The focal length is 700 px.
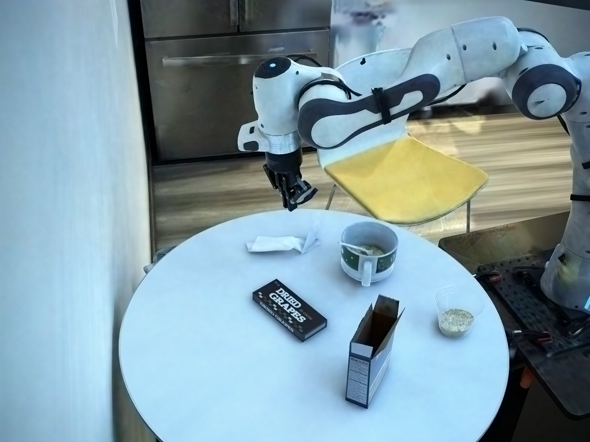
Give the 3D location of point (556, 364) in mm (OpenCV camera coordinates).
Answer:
(575, 316, 1545)

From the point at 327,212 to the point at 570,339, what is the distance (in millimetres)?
625

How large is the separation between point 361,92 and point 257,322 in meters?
1.19

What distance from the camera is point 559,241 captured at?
1.88 m

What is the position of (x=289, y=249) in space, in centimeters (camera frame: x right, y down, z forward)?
(-1.3, 6.3, 153.8)

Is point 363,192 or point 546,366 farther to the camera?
point 363,192

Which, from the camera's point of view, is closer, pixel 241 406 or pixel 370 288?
pixel 241 406

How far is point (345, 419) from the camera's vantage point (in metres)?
1.22

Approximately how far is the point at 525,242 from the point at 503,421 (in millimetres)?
481

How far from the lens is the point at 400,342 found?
1361mm

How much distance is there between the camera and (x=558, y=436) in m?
2.44

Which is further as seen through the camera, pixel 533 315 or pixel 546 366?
pixel 533 315

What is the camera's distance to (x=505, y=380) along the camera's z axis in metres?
1.29

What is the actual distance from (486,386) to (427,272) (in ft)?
1.03

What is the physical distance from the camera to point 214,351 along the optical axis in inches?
52.39

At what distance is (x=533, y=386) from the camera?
102.86 inches

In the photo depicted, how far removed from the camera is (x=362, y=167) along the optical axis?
2411 millimetres

